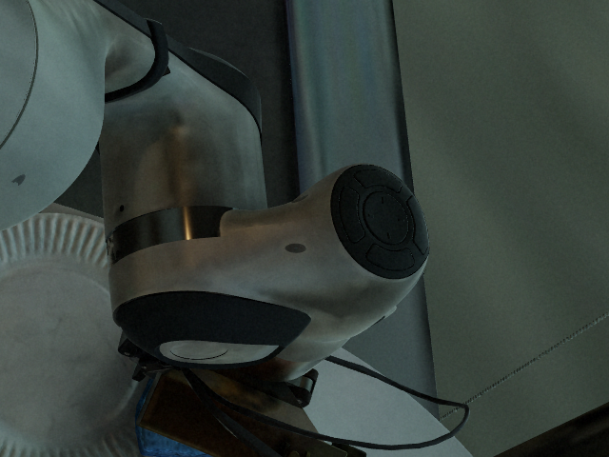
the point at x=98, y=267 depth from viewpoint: 103 cm
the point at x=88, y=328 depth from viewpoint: 101 cm
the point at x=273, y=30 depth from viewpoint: 236 cm
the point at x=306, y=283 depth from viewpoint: 69 cm
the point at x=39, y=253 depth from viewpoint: 101 cm
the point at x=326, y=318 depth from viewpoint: 73 cm
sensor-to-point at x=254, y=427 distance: 81 cm
